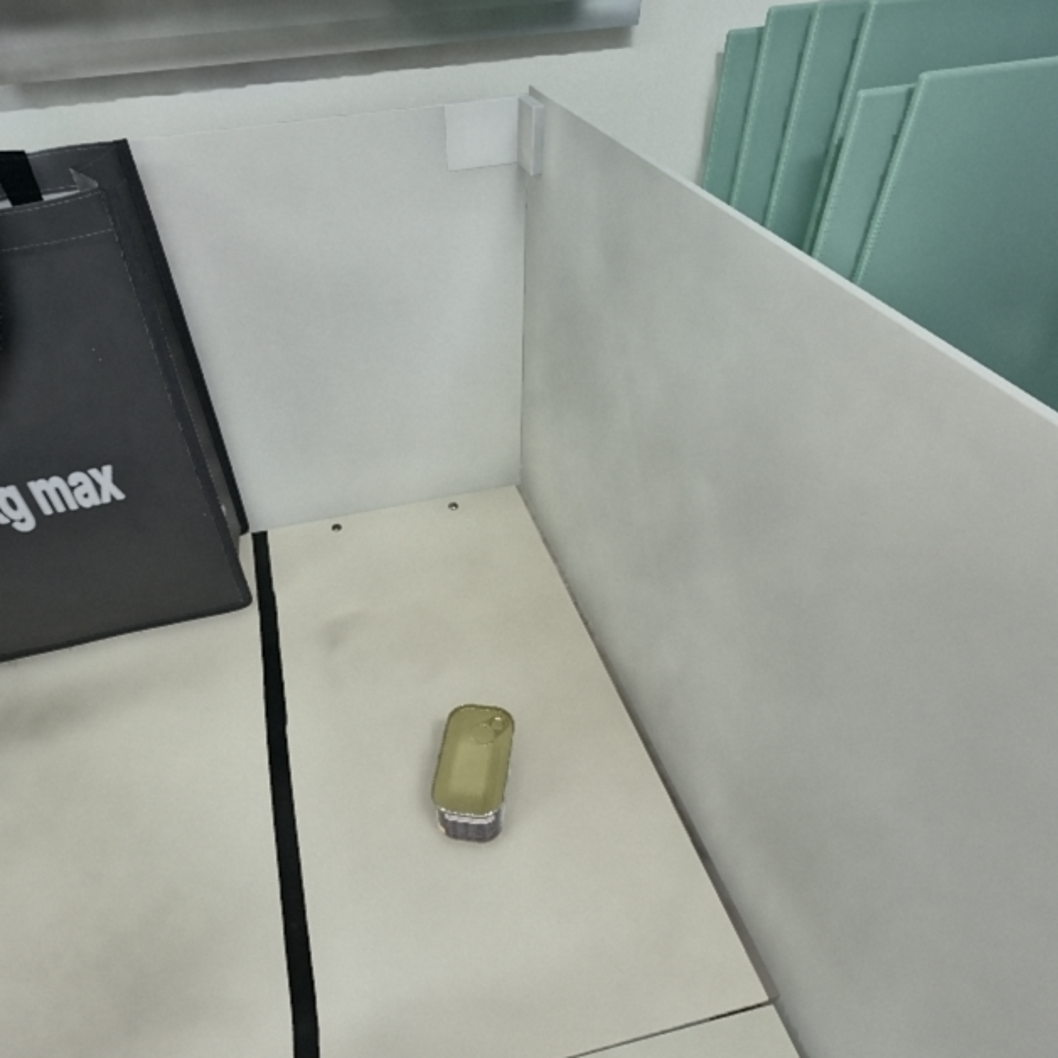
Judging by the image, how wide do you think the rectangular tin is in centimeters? ~5.8 cm
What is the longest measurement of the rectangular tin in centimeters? ~10.8 cm
